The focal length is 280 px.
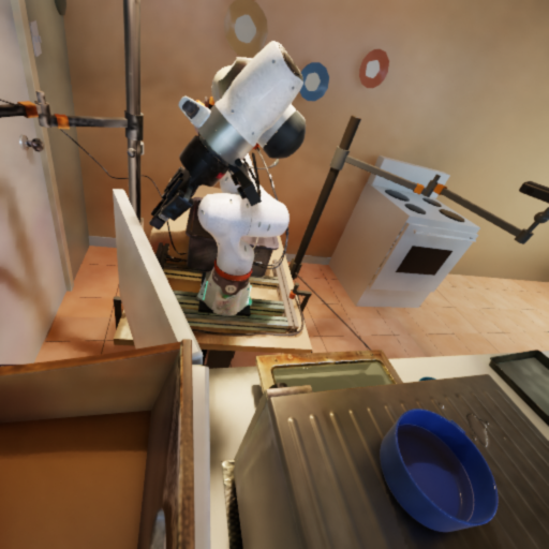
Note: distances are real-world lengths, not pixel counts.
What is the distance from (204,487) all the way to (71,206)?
6.810 feet

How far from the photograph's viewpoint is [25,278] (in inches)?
51.31

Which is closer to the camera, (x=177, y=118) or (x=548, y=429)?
(x=548, y=429)

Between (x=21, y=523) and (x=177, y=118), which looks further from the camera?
(x=177, y=118)

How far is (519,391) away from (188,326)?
1019mm

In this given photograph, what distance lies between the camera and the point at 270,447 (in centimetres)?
33.5

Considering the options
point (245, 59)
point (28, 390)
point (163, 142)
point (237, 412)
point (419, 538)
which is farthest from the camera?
point (163, 142)

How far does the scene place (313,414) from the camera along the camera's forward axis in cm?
35.2

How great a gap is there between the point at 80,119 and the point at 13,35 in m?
0.760

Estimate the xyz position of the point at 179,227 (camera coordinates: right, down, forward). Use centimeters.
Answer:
(-44.8, -22.0, 134.3)

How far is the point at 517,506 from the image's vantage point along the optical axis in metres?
0.329

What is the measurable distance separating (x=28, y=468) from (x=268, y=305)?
85.6 centimetres

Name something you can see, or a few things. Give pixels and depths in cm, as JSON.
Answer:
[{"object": "blue bowl", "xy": [449, 483], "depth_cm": 31.0}]

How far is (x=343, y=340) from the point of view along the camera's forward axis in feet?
7.210

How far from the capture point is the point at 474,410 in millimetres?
426

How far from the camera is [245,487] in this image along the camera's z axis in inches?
16.44

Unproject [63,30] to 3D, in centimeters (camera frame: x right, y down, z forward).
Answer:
(-110.5, -127.9, 149.3)

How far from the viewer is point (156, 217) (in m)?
0.516
